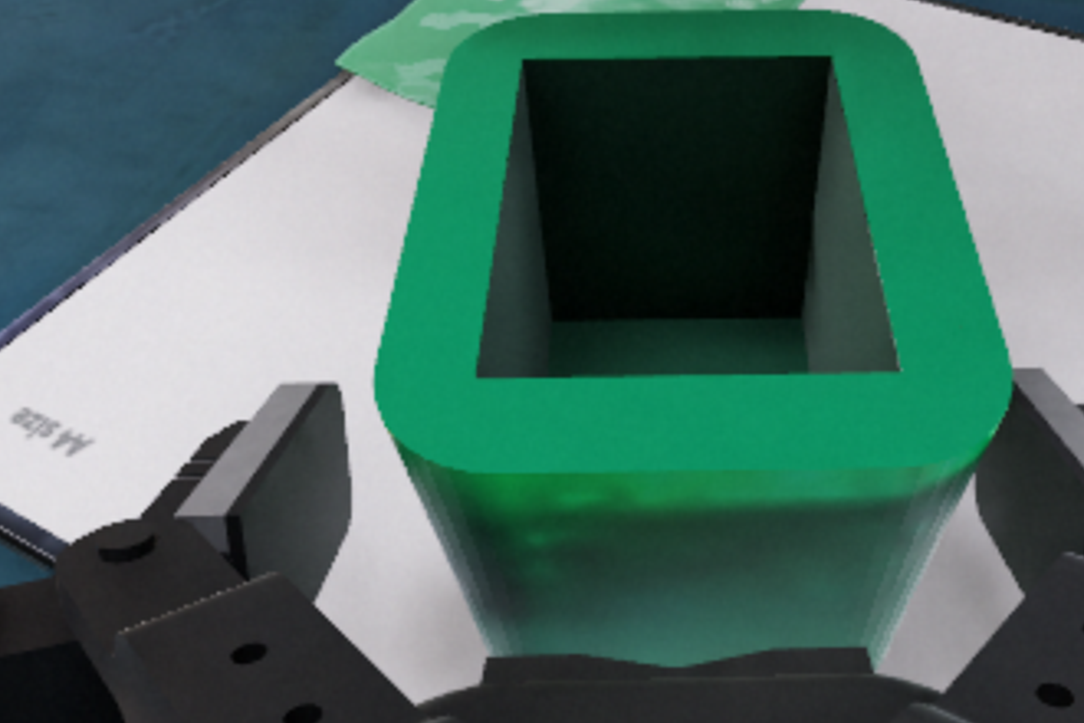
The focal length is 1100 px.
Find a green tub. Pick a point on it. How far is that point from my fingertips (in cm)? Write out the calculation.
Where the fingertips would meet: at (664, 421), depth ~ 15.5 cm
Green tub: at (658, 310), depth ~ 19.5 cm
Forward = object depth - fingertip depth = 19.5 - 15.5 = 4.0 cm
Right of the fingertips ~ -0.2 cm
Down from the fingertips ~ -1.4 cm
Distance = sqrt(forward**2 + right**2 + down**2) = sqrt(4.0**2 + (-0.2)**2 + (-1.4)**2) = 4.2 cm
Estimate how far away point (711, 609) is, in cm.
13.1
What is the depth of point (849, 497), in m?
0.11
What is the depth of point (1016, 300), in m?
0.21
